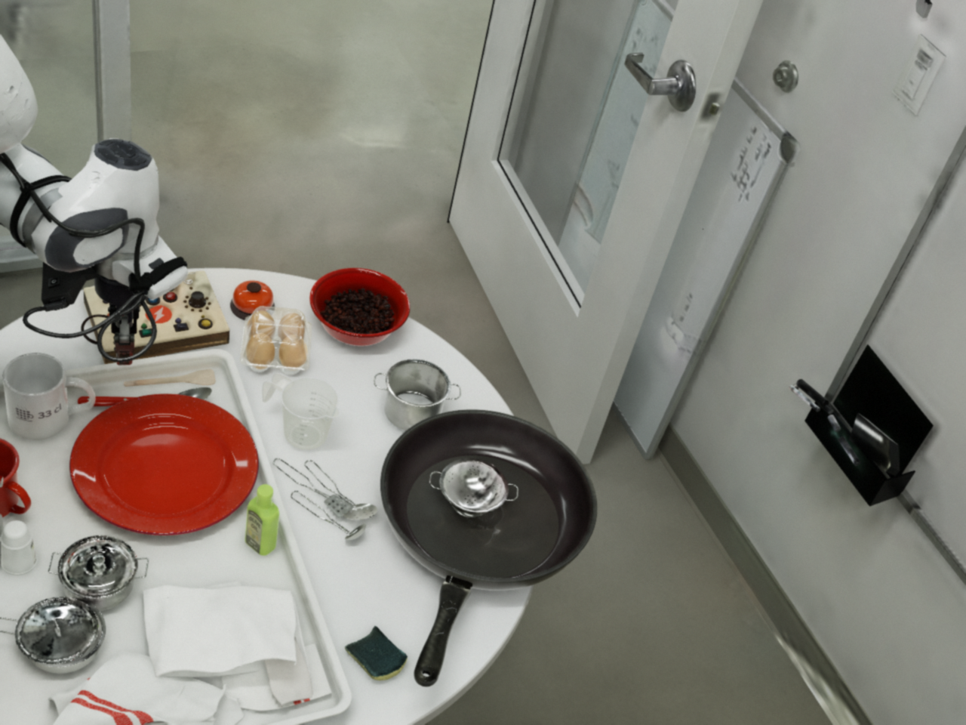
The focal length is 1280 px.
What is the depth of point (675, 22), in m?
2.315
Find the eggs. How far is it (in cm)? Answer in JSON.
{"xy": [285, 327], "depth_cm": 197.5}
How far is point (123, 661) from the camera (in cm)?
155.9
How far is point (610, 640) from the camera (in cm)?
264.6
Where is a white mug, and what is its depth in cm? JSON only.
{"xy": [32, 416], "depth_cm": 178.1}
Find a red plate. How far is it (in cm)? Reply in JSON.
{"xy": [200, 466], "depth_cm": 183.3}
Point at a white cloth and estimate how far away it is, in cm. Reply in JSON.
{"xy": [231, 614], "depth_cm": 163.0}
